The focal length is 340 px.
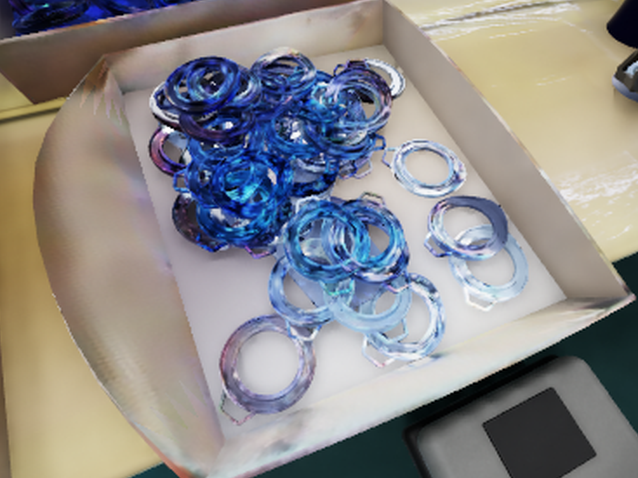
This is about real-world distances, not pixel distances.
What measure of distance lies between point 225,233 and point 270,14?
10.67 inches

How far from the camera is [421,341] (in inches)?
10.23

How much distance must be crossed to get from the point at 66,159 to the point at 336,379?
29.6 centimetres

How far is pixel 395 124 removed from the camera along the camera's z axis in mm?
378

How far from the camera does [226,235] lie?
28.5 cm

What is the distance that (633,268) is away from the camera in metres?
1.161

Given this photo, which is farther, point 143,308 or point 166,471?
point 166,471

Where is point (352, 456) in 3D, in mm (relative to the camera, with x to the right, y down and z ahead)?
(83, 565, 852)

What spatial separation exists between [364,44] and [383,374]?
0.385 metres

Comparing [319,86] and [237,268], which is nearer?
[237,268]

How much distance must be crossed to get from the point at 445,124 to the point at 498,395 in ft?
2.247

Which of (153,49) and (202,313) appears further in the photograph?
(153,49)

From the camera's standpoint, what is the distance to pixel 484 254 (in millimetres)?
293

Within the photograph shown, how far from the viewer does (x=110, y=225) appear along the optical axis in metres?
0.288

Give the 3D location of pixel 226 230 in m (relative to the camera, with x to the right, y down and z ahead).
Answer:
(-0.076, -0.005, 0.284)

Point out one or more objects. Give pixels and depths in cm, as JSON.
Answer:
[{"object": "pale blue ring", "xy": [458, 265], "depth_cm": 29.7}, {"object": "glossy blue ring", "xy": [279, 167], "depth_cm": 31.3}]

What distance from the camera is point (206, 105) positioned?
1.054 feet

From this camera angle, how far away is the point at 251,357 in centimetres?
25.4
